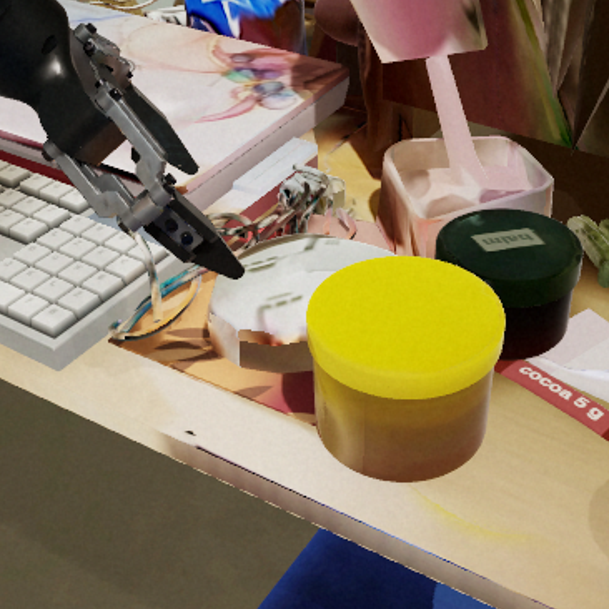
Of the surface at x=187, y=208 and the long green strand at x=608, y=250, nearest the camera position is the surface at x=187, y=208.
The depth gap between the yellow-lidded jar at x=435, y=430 and the farther surface at x=440, y=47 is 15.0 cm.
Looking through the camera, the surface at x=445, y=460 is about 44.5 cm away.
Comparing the surface at x=74, y=285 and the surface at x=465, y=288, the more distant object is the surface at x=74, y=285.
From where the picture was taken, the surface at x=12, y=265 is about 56.8 cm away.
